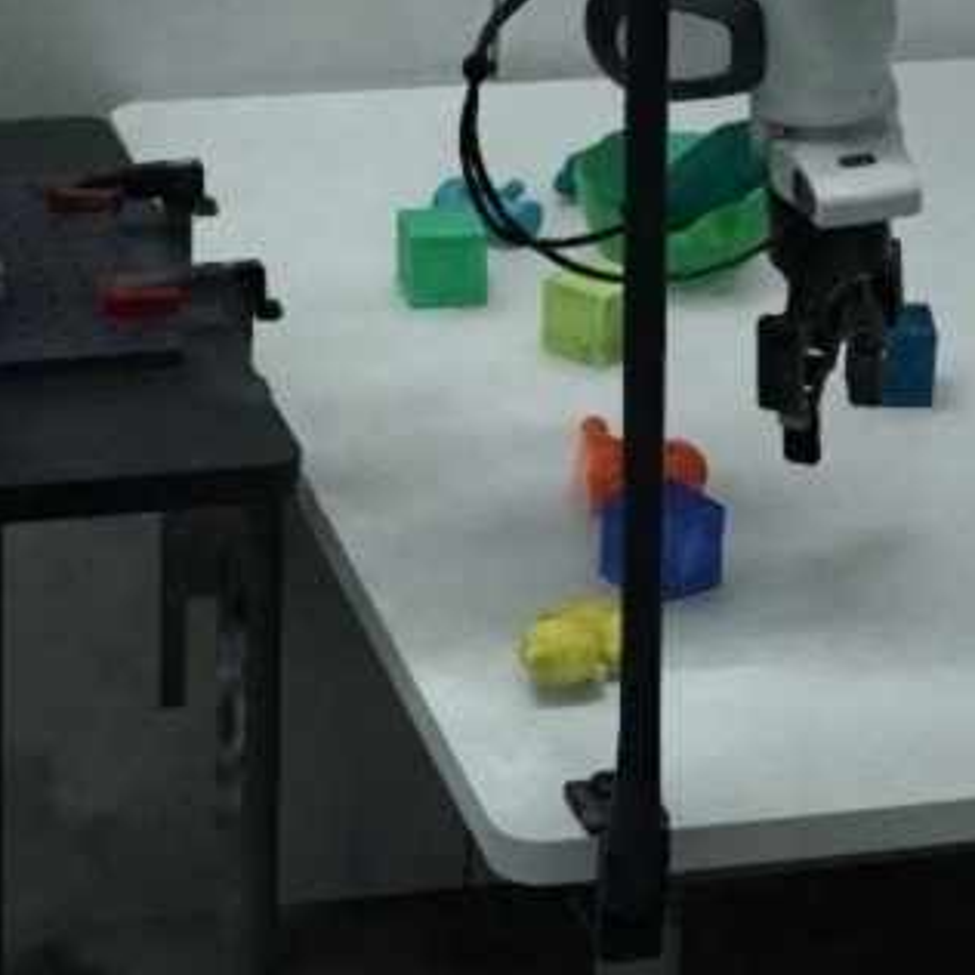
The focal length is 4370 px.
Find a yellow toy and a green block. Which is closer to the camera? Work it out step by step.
Yellow toy: at (556, 640), depth ≈ 251.1 cm
Green block: at (452, 269), depth ≈ 305.0 cm
Compare the depths: 251.1 < 305.0
Closer to the camera: yellow toy
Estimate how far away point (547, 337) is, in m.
2.99
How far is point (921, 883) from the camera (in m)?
3.85
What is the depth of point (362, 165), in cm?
331.7
